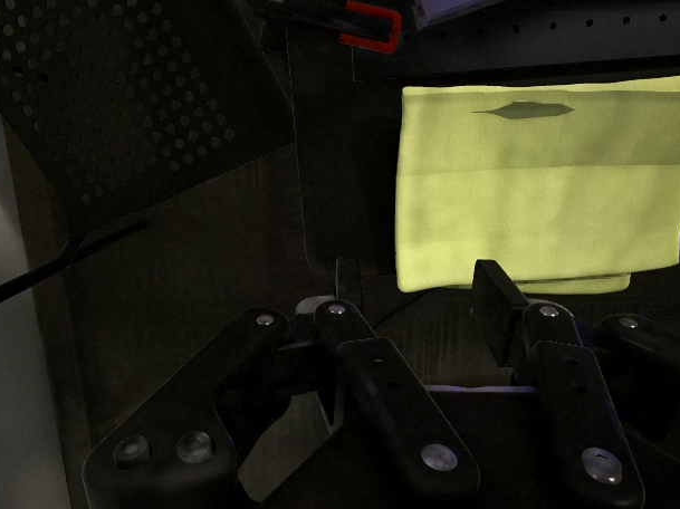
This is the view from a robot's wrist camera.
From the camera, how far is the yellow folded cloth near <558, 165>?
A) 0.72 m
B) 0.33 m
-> B
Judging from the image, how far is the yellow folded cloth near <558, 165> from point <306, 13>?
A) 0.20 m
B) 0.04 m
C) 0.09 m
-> A
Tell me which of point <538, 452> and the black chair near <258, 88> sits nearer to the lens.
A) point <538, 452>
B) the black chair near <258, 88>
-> A
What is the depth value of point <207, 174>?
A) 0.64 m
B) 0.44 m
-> A
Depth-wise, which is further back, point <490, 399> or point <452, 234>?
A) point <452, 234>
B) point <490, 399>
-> A
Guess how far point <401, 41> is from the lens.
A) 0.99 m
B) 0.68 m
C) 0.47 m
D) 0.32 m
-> D
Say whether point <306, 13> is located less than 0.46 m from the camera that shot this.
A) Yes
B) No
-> A
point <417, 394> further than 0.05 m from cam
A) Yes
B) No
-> A
